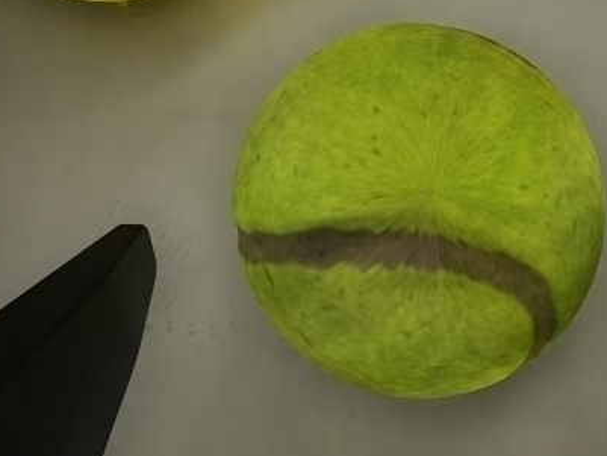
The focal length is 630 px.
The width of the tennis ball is 5.6 centimetres.
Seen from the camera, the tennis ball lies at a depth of 8.0 centimetres.
